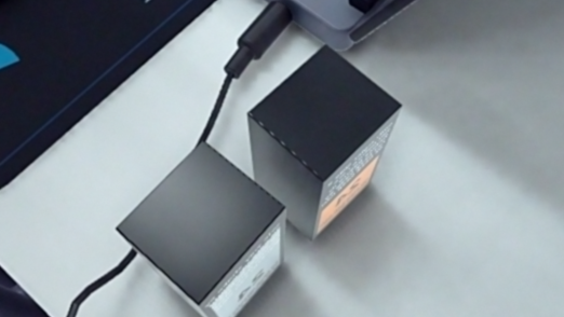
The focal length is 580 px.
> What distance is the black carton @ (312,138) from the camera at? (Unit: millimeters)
165
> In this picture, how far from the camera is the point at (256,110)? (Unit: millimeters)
168
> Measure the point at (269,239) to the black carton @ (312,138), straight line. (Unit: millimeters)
32
